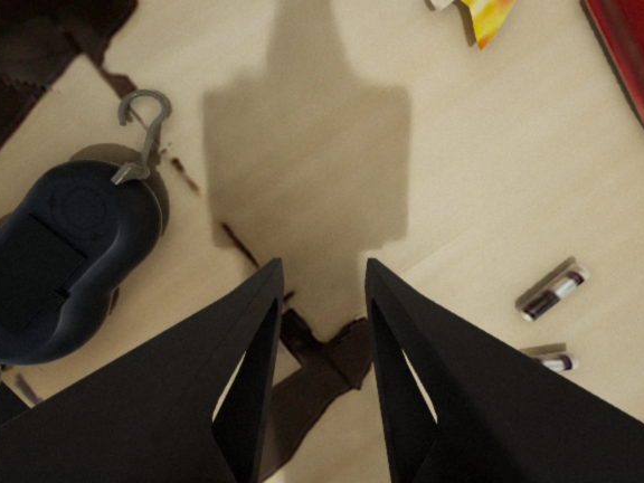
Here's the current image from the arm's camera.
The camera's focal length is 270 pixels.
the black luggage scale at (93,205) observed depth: 12.0 cm.
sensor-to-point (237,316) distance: 5.5 cm.
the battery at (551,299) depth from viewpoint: 15.5 cm.
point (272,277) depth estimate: 8.1 cm.
